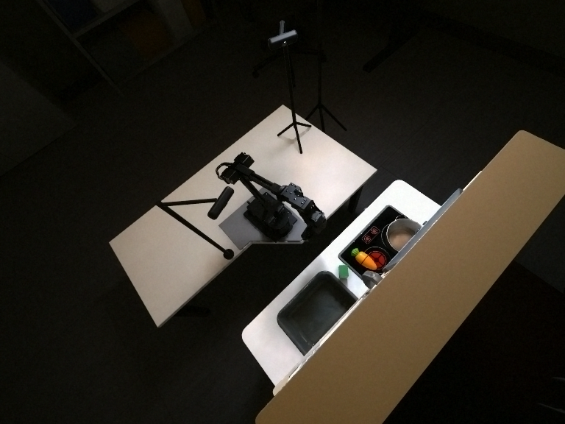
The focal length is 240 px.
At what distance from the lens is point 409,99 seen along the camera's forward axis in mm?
1776

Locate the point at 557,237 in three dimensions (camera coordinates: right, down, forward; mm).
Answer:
(1442, 133, 1267)

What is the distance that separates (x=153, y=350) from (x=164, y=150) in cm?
138.8

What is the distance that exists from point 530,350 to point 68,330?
2.41 m

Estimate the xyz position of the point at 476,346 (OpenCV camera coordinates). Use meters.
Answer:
(0.902, 0.625, 1.123)

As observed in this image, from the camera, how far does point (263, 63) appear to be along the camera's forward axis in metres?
2.01

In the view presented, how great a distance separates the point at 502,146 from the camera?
1.52 metres

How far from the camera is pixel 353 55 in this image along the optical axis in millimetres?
2047

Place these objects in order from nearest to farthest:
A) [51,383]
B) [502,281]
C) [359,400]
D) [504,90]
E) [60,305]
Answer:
[359,400]
[502,281]
[51,383]
[60,305]
[504,90]

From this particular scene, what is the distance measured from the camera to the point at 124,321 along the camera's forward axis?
1.40 metres

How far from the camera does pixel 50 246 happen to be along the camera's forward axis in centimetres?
168.6

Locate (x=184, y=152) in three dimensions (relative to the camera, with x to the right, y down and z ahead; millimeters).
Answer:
(-759, -458, 1866)

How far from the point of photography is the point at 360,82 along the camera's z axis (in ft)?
6.26

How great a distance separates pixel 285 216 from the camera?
0.96m

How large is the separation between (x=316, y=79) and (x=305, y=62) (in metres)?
0.25

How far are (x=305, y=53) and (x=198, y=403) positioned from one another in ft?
8.12

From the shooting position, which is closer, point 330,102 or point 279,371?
point 279,371

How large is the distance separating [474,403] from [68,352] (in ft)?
6.82

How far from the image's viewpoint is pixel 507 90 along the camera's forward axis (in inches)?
66.32

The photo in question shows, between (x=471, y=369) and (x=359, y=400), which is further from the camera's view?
(x=471, y=369)

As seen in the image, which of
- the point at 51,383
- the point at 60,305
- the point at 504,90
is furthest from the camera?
the point at 504,90

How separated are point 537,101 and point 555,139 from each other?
12.44 inches

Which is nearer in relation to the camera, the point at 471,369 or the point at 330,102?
the point at 471,369
